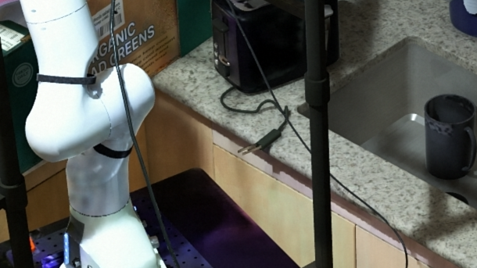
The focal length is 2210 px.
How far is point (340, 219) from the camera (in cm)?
440.7
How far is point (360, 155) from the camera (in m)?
4.384
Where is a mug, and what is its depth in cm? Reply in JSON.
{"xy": [443, 155], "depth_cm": 462.4}
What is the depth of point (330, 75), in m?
4.600
